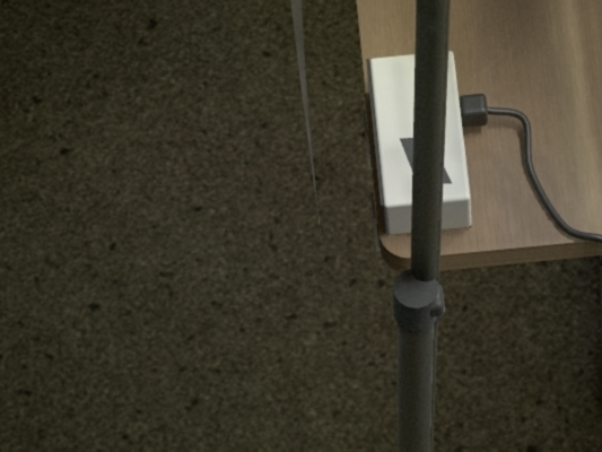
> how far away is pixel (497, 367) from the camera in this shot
3.01 meters.
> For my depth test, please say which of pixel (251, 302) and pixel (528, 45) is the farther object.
Pixel (251, 302).
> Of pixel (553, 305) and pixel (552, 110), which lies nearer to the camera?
Pixel (552, 110).
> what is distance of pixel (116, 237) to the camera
3.13 meters.
